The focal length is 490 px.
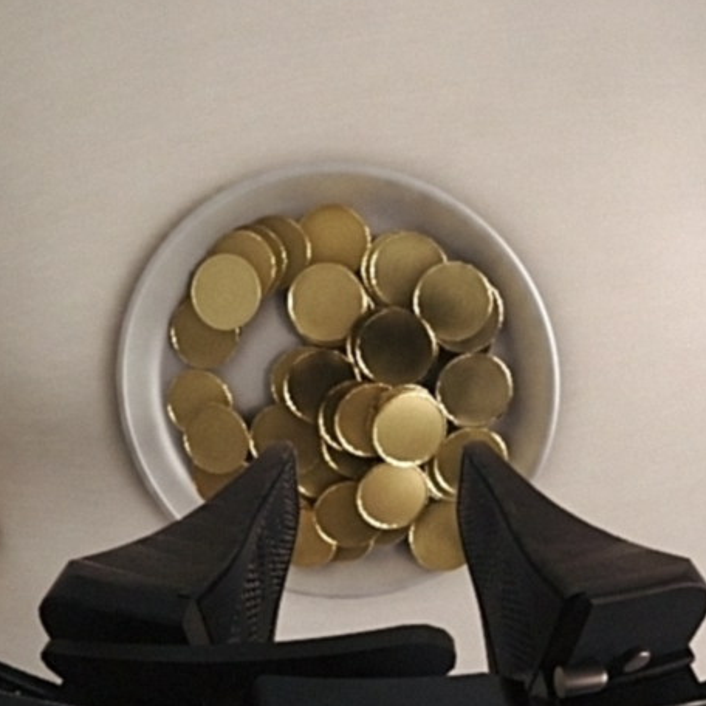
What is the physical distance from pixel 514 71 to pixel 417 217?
0.090 meters

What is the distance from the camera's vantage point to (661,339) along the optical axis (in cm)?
20.9

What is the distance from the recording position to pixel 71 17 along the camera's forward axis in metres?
0.210

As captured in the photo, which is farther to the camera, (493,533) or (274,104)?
(274,104)

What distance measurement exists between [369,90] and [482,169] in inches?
2.55

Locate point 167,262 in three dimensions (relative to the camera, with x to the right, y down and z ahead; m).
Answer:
(-0.084, -0.039, 0.208)

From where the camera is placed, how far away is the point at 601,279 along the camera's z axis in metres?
0.208

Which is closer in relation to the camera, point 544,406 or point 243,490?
point 243,490

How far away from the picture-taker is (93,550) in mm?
249

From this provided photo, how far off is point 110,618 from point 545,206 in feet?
0.722

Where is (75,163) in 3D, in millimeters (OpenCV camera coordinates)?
(-151, -98, 221)

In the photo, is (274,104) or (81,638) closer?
(81,638)

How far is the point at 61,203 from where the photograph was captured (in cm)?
22.4

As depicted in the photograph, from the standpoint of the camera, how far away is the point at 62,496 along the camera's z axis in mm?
246

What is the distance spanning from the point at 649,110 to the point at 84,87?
0.302 m

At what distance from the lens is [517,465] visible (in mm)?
212

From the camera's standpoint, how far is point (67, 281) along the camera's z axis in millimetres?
229

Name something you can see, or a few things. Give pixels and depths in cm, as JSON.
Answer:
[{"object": "gray plate", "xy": [154, 428], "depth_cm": 22.6}, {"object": "gold coin", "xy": [394, 361], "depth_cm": 20.9}]
